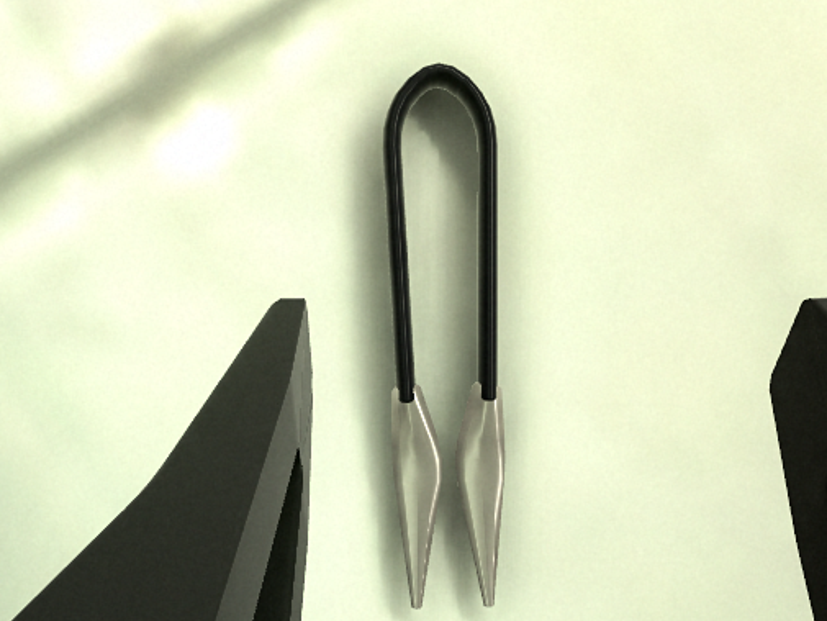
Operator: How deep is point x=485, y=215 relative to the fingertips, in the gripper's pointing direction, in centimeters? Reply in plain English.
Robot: Projected onto the approach axis, the distance from the fingertips to point x=485, y=215 comes to 7.6 cm.
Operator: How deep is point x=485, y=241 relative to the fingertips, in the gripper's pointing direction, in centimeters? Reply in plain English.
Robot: Projected onto the approach axis, the distance from the fingertips to point x=485, y=241 comes to 7.2 cm.
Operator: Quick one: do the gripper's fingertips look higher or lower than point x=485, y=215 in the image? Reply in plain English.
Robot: The gripper's fingertips are lower in the image.
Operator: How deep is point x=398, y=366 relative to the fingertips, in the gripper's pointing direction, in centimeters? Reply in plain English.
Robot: Projected onto the approach axis, the distance from the fingertips to point x=398, y=366 comes to 5.4 cm.
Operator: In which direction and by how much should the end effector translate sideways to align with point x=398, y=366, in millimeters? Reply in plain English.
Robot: The left/right displacement of point x=398, y=366 relative to the tool tip is 15 mm to the left.
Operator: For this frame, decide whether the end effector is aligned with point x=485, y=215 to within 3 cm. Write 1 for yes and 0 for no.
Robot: 0
